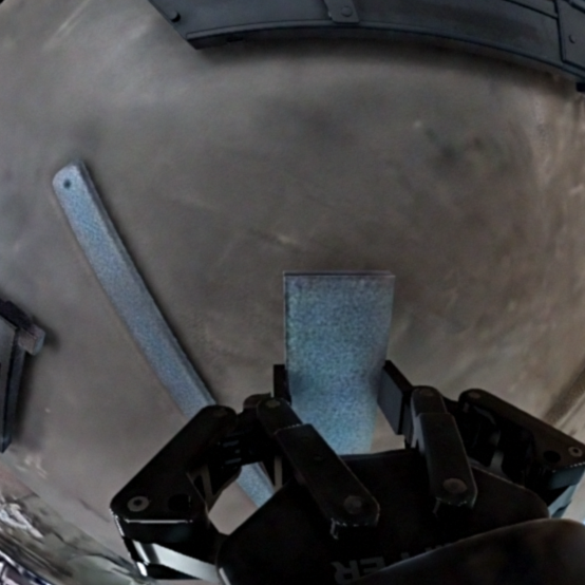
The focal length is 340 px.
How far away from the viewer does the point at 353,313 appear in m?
0.143

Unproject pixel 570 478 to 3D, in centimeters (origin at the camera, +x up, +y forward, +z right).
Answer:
(-5.2, 6.5, 8.2)

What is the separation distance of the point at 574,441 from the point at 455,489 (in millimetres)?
54

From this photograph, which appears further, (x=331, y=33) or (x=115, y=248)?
(x=115, y=248)

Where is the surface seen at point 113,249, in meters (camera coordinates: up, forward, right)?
(0.031, 0.212, -0.123)

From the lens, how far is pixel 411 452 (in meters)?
0.088

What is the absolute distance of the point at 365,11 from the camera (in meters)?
0.147

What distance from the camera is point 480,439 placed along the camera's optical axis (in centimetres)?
11.5

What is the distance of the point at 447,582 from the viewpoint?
25 millimetres

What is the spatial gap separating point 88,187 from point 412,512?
246mm

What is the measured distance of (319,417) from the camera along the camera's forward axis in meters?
0.162

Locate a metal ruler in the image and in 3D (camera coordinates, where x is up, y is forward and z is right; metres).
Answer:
(128, 289), at (0.003, 0.223, -0.117)

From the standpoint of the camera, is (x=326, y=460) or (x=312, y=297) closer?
(x=326, y=460)

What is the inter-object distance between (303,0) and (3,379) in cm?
36.7

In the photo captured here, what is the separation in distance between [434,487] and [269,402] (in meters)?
0.066

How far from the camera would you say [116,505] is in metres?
0.061

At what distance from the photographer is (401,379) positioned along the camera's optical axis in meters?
0.138

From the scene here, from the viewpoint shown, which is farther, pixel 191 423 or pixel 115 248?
pixel 115 248
